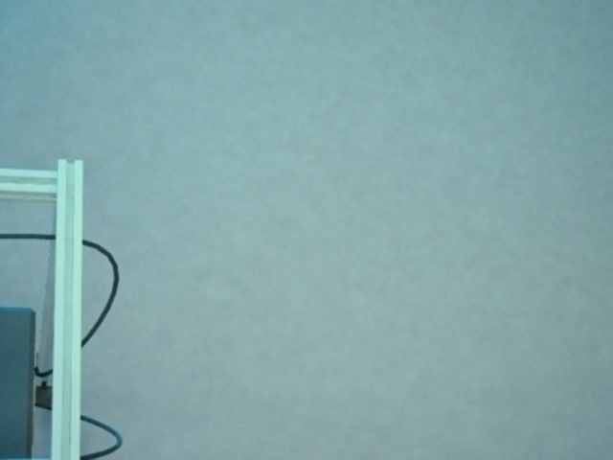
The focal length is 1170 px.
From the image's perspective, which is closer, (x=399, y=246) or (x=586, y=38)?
(x=399, y=246)

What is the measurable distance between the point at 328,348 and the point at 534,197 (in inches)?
16.70

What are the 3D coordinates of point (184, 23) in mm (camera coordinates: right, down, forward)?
(-184, -310, 1766)

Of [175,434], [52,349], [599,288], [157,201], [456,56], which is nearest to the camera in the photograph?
[52,349]

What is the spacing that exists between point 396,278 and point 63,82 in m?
0.55

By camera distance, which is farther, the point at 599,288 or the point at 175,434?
the point at 599,288

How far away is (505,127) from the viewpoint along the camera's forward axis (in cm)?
182.5

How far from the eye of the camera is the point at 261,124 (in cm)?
172.2

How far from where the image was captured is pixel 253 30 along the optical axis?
1.79 metres

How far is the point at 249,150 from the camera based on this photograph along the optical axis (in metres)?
1.70

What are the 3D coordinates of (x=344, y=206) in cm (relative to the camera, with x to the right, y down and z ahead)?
(5.5, -3.4, 169.5)

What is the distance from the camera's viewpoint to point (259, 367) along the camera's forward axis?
1.56 m

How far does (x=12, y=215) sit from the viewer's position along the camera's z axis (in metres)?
1.57

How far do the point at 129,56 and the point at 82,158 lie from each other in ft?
0.61

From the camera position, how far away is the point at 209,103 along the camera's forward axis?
171.5cm

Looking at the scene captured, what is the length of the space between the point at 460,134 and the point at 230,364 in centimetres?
52.9

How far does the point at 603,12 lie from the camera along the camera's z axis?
6.491 feet

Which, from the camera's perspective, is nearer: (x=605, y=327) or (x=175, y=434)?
(x=175, y=434)

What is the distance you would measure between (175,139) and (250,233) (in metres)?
0.18

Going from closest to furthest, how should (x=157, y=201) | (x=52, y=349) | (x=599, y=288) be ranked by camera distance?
(x=52, y=349)
(x=157, y=201)
(x=599, y=288)

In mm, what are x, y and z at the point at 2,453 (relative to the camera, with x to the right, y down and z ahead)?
(-260, 191, 1003)

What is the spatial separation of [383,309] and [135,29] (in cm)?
55.4

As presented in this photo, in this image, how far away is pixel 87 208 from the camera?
1597 mm
